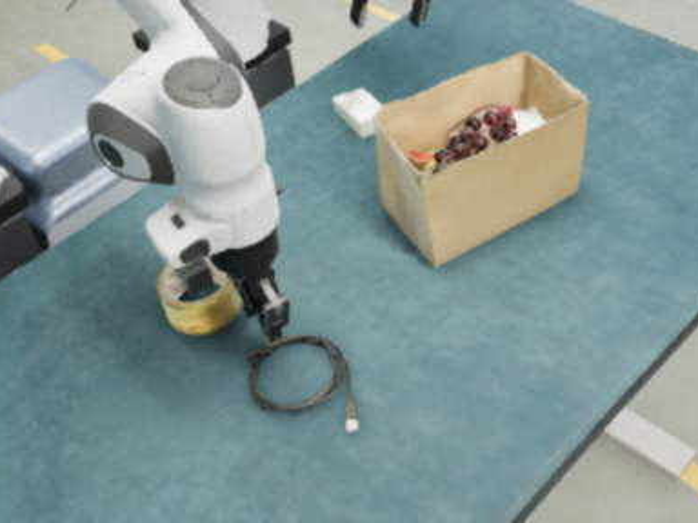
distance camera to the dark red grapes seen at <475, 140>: 117 cm
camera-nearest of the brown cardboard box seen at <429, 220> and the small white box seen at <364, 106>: the brown cardboard box
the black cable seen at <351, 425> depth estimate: 105 cm
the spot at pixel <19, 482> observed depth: 106 cm
